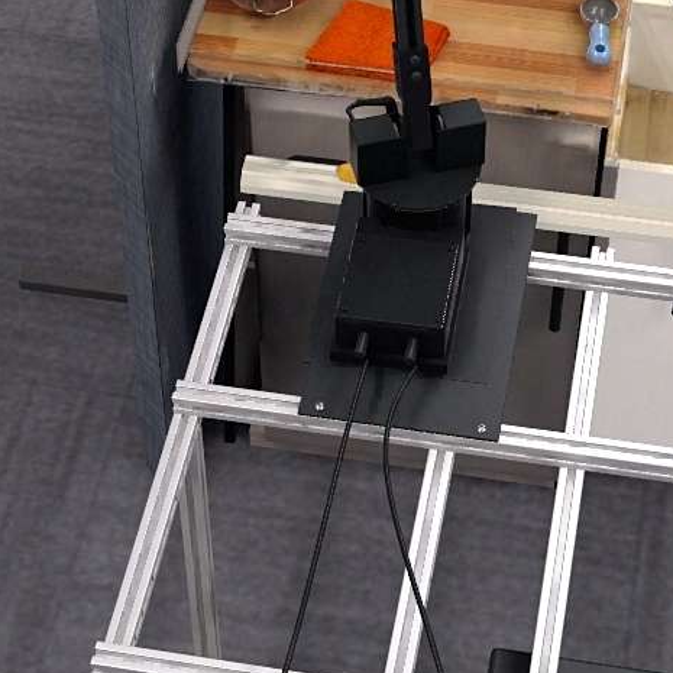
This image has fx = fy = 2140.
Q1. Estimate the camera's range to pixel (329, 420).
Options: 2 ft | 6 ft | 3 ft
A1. 6 ft

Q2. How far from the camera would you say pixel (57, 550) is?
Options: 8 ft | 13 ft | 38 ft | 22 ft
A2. 8 ft

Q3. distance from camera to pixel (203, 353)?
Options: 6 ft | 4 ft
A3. 6 ft

